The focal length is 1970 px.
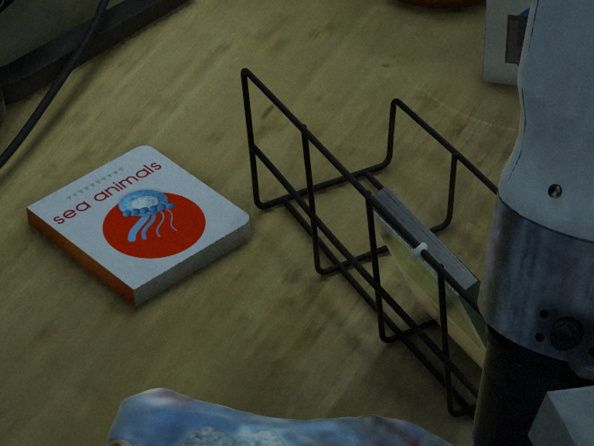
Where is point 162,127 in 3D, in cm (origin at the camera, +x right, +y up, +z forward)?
(-8.4, 5.9, 122.6)

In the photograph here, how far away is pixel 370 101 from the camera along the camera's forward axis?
1242 millimetres

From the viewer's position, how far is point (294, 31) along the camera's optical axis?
4.278ft

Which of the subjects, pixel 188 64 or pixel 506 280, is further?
pixel 188 64

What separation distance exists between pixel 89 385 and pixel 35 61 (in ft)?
0.928

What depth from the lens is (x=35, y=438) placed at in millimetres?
1022

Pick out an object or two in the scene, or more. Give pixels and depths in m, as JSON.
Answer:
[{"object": "black holder", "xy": [380, 209], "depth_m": 0.985}]

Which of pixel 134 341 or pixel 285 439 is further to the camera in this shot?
pixel 134 341

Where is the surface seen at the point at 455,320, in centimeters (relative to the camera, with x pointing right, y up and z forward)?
(8.2, -5.0, 101.3)

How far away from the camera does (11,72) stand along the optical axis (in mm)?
1245

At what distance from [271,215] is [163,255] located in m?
0.079

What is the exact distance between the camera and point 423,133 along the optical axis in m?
1.215

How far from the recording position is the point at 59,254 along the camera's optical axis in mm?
1134

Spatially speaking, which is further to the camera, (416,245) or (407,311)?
(407,311)

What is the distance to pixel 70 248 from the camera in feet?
3.696

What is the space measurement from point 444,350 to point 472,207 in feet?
0.617

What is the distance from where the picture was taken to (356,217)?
3.785 ft

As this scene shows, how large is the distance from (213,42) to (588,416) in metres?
0.688
